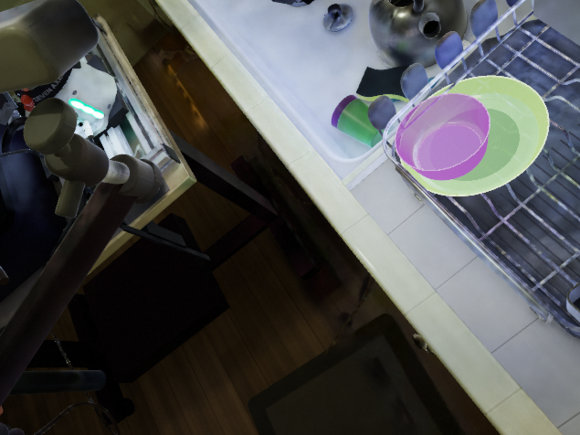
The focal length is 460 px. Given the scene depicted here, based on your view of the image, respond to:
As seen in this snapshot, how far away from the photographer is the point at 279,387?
1.669 metres

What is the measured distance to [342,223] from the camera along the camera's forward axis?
0.739 metres

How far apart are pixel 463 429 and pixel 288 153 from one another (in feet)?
3.563

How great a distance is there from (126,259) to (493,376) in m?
1.550

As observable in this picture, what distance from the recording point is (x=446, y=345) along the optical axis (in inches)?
24.70

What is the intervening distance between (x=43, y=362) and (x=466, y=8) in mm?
1733

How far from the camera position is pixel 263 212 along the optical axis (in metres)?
1.654

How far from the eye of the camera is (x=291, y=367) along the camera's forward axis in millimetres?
1679

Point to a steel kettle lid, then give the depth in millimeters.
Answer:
(343,11), 1078 millimeters

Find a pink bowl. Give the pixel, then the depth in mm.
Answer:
[439, 154], 639 mm

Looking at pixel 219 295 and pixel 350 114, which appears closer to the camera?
pixel 350 114

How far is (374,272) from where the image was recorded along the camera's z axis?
2.282 ft

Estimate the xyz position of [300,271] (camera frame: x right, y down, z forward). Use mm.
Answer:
(39, 191, 1633)

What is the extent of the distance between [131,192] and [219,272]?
161.4 cm

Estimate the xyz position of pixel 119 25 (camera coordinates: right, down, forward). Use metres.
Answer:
(-0.854, -0.962, 2.322)

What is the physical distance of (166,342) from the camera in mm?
1664

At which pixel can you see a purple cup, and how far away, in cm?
(350, 99), 93.6 cm

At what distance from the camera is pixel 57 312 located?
1.139 ft

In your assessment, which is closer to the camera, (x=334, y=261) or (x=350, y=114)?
(x=350, y=114)

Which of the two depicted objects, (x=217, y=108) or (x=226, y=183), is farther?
(x=217, y=108)
